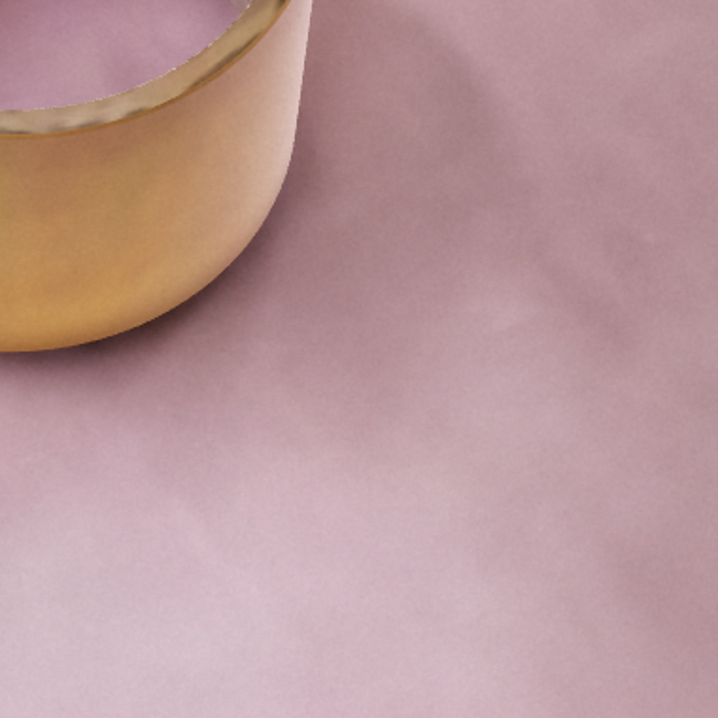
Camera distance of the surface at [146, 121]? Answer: 535 mm
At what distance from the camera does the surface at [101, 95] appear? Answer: 604 mm
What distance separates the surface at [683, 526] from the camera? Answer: 577 mm
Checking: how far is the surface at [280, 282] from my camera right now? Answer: 591 mm
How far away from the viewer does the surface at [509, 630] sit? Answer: 567 mm
